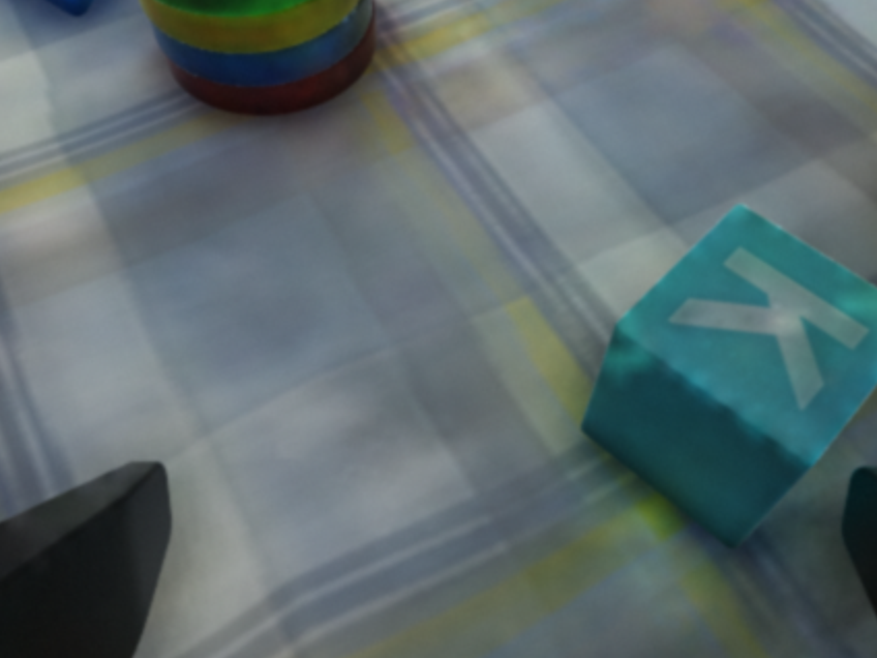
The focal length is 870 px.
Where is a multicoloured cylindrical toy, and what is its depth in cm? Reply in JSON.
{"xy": [259, 36], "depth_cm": 15.5}
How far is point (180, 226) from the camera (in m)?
0.159
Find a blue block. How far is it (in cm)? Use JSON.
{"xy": [745, 404], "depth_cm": 10.5}
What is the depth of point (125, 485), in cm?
9.9
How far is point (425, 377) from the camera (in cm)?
14.2
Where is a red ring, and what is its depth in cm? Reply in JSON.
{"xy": [232, 98], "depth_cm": 17.0}
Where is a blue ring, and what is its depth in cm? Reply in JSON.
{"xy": [350, 30], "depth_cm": 16.7}
